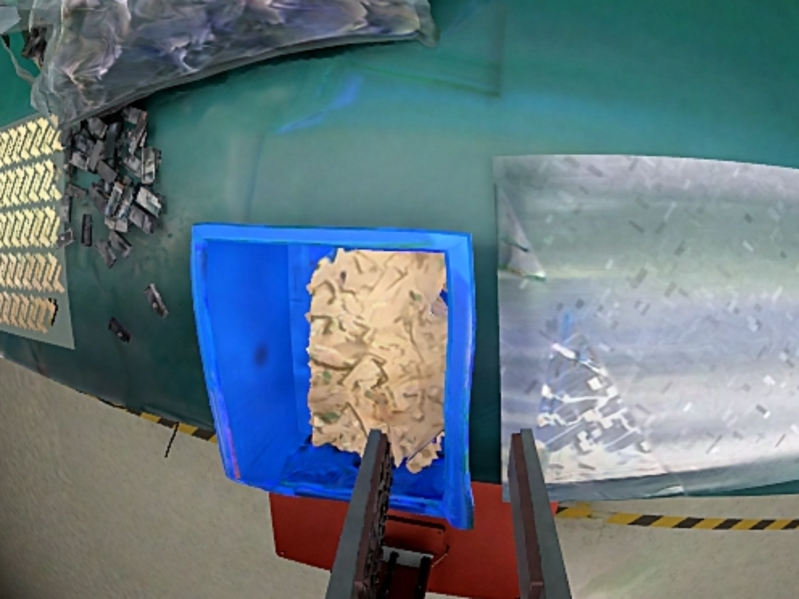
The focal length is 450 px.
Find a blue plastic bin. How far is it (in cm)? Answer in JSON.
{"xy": [273, 456], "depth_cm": 20.8}
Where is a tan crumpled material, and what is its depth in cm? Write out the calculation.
Position in the image: (382, 356)
Edge pixels: (351, 355), (404, 366)
Apparent size = √((404 - 351)² + (366 - 355)²) = 54 px
True size ≈ 2.6 cm
Distance from the camera = focal length × true size / apparent size = 450 × 2.6 / 54 = 21.7 cm
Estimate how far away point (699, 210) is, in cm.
18.3
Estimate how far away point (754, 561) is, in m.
1.071
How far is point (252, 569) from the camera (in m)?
1.241
